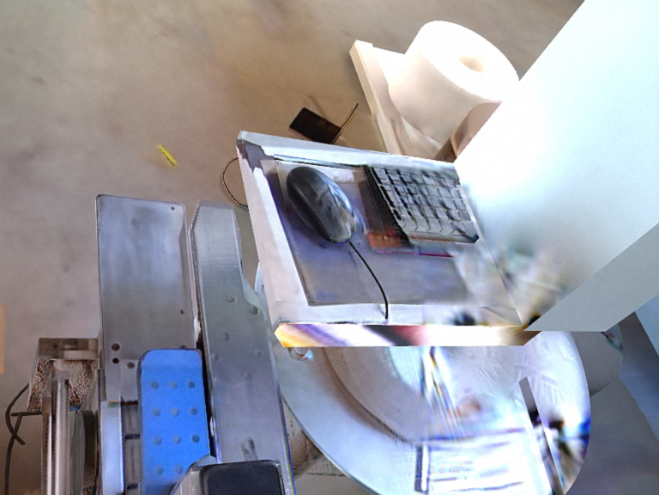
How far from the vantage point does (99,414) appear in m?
0.843

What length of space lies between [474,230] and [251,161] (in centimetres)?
29.5

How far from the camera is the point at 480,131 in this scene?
0.892 metres

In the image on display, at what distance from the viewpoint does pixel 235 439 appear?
0.878 meters

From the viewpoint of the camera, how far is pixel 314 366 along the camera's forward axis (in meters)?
1.066

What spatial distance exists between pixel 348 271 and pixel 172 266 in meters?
0.377

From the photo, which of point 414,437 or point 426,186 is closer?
point 426,186

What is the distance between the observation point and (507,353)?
1268 mm

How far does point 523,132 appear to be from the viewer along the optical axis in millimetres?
819

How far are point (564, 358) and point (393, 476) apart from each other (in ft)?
1.650

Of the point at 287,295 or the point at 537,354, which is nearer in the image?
the point at 287,295

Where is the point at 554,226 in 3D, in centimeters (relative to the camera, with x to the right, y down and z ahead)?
(25.8, -2.4, 76.6)

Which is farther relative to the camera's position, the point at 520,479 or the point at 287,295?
the point at 520,479

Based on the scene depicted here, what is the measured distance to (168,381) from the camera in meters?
0.825

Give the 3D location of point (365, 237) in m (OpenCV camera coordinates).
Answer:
(0.042, -0.012, 0.790)

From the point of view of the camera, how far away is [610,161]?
0.703 metres

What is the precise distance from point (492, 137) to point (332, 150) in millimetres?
211
